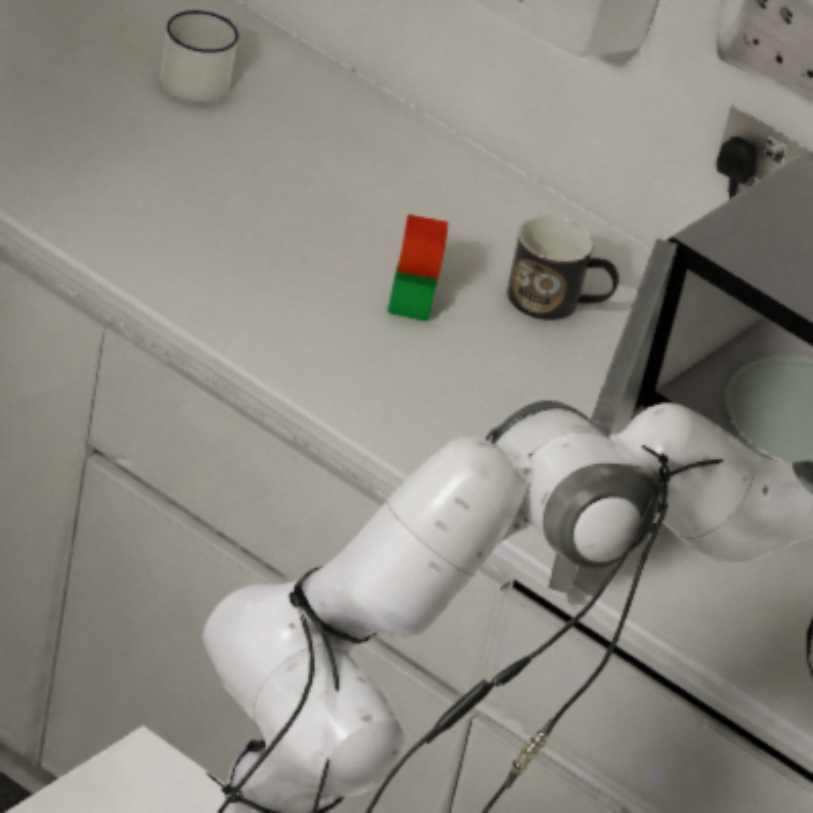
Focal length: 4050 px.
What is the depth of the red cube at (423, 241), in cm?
474.8
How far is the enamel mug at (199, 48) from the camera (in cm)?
526.5
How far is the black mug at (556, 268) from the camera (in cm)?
476.2
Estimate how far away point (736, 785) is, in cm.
440.8
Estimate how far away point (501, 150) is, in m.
5.05
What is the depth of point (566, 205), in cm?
500.4
